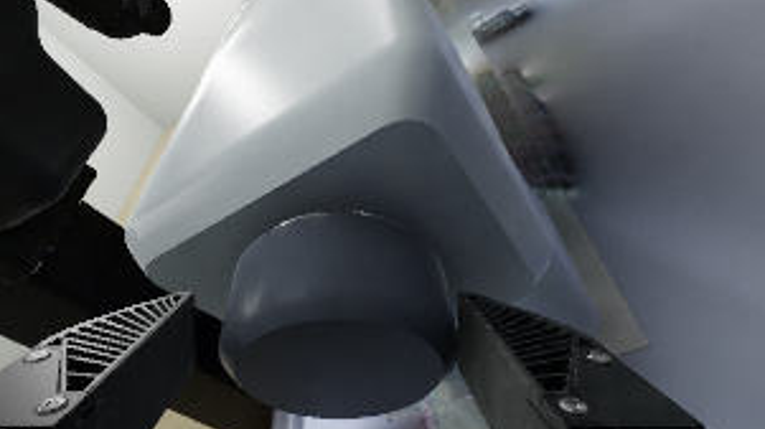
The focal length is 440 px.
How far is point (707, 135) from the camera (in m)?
0.312
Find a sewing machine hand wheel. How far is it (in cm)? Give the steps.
Position in the image: (331, 331)
Edge pixels: (226, 314), (452, 314)
Apparent span = 452 - 226 = 226 px
True span: about 6.6 cm
Distance = focal length * true span / apparent span = 440 * 6.6 / 226 = 12.8 cm
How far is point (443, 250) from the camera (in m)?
0.157
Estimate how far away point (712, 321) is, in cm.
24.3
